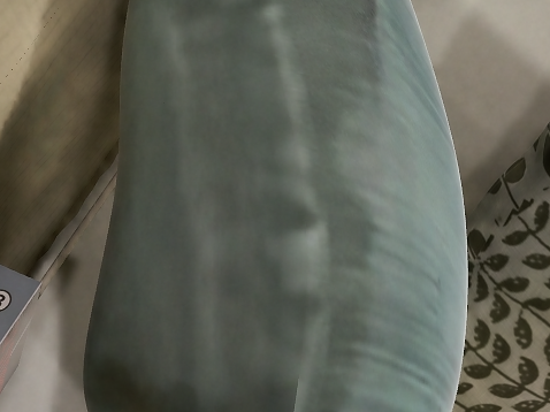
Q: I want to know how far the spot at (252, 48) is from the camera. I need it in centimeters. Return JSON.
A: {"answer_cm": 25.4}
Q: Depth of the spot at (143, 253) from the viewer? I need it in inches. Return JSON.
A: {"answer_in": 10.8}
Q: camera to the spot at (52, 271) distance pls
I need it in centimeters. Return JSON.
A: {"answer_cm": 46.8}
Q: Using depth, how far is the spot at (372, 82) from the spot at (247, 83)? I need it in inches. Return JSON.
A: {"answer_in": 1.9}
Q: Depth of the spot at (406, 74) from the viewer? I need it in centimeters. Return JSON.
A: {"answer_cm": 29.3}
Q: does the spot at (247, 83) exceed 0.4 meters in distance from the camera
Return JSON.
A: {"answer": false}
